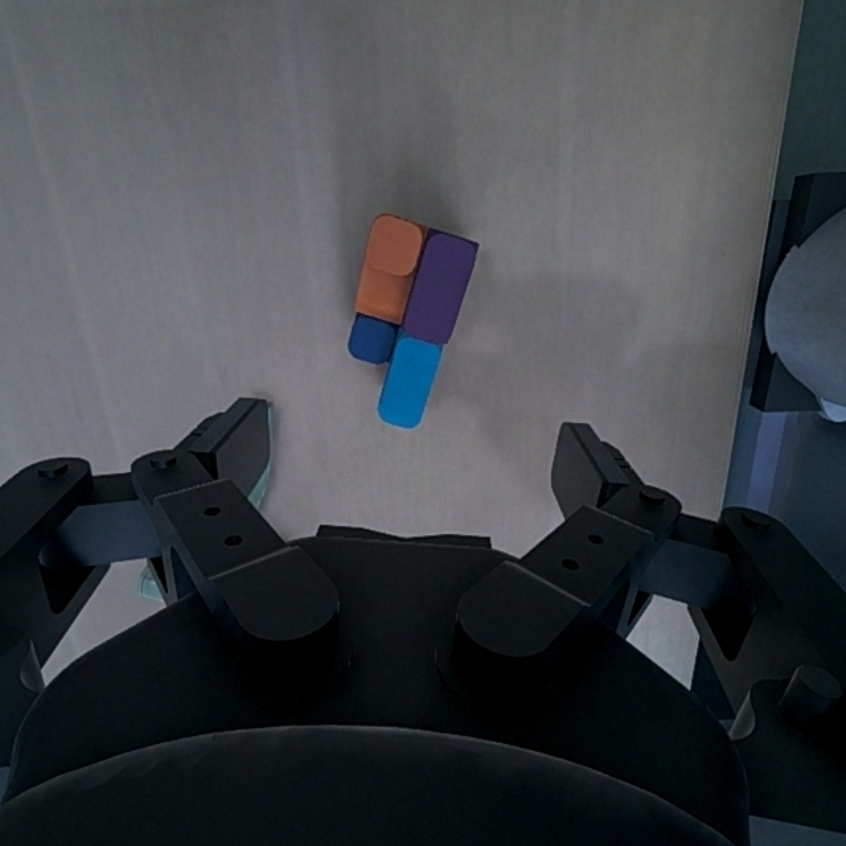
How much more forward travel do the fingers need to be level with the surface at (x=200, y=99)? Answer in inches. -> 10.0 in
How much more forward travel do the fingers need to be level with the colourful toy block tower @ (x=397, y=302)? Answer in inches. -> 7.0 in
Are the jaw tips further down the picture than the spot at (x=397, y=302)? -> yes
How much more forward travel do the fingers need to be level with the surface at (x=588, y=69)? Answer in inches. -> 10.2 in
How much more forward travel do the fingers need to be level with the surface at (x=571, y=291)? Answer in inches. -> 9.9 in
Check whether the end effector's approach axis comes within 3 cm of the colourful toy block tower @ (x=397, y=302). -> yes
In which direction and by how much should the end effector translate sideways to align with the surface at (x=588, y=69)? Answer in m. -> right by 0.108 m
